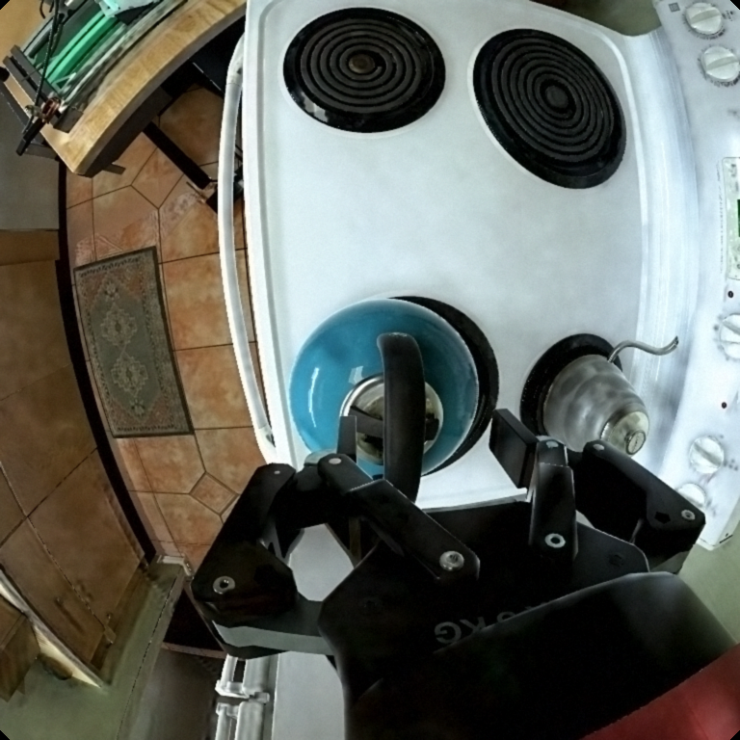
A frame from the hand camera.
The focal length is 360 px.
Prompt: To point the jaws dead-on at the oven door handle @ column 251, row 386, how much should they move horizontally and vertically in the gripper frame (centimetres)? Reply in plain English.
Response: The gripper should go 17.7 cm left and 9.0 cm down.

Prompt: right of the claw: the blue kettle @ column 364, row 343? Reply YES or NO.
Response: NO

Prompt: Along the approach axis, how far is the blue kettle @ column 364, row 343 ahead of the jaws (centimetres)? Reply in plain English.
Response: 14.7 cm forward.

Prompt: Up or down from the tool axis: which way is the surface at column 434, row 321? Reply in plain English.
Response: In the tool frame, the vertical direction toward the surface at column 434, row 321 is up.

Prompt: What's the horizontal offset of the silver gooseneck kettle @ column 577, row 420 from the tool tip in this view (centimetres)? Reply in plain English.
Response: Just about 23.8 cm right.

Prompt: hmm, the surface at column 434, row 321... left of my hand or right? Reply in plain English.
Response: Should be right.

